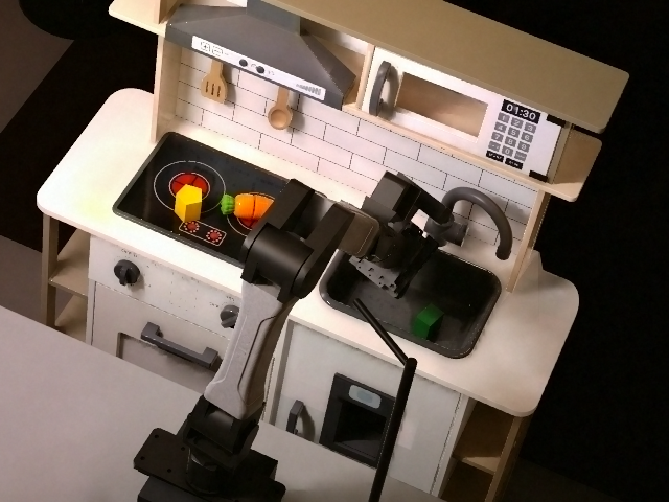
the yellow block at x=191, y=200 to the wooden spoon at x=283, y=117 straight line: 0.2m
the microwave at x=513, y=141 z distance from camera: 2.6m
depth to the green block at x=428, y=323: 2.8m
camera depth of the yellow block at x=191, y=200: 2.8m
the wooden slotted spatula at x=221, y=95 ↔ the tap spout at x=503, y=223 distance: 0.5m
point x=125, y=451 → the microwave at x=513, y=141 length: 0.7m
